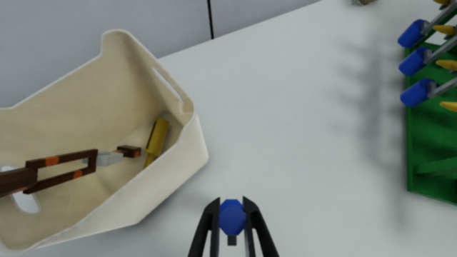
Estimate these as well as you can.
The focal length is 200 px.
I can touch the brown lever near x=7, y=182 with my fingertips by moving 5 inches to the left, 0 inches up and 0 inches forward.
